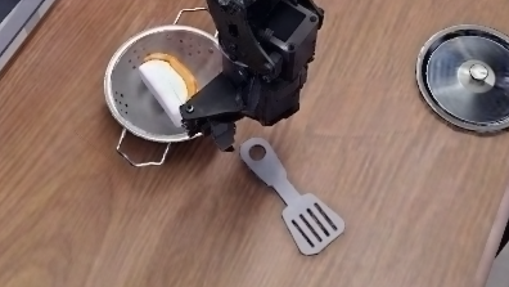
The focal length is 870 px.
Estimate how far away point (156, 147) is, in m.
0.647
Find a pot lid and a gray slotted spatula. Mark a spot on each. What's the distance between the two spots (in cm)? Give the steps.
Pot lid: pixel (469, 97), depth ≈ 68.2 cm
Gray slotted spatula: pixel (266, 167), depth ≈ 63.9 cm
Difference across the image ≈ 16.5 cm
Depth difference = 68.2 − 63.9 = 4.3 cm
Total distance = √(difference across the image² + depth difference²) = √(16.5² + 4.3²) = 17.1 cm
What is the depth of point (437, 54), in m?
0.704
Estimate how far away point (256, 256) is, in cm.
60.6
